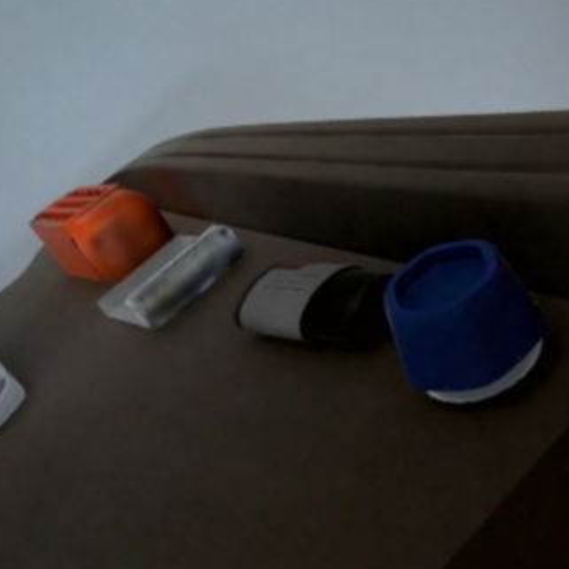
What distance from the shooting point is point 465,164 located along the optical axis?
176 millimetres

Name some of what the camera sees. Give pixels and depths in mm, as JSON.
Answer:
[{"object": "blue cap", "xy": [450, 354], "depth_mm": 135}]

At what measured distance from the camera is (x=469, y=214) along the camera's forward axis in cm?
16.8

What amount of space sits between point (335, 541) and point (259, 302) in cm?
8.5

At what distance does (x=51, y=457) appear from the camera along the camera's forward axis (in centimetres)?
22.4

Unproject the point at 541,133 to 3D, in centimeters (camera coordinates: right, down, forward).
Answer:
(6.3, -3.7, 17.2)

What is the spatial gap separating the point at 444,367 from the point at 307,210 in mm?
114

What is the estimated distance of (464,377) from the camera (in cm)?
13.6

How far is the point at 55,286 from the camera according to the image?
0.374 m

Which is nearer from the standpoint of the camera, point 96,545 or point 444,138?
point 96,545

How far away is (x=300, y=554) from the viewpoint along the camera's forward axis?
138 mm

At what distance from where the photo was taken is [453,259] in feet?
0.492

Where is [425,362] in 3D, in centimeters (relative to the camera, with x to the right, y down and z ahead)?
(2.8, 1.5, 13.9)

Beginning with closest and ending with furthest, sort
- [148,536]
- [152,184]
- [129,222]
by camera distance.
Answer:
1. [148,536]
2. [129,222]
3. [152,184]

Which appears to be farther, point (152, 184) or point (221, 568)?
point (152, 184)

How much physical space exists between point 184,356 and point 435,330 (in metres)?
0.118

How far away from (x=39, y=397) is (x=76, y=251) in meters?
0.089

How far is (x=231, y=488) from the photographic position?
0.544 ft
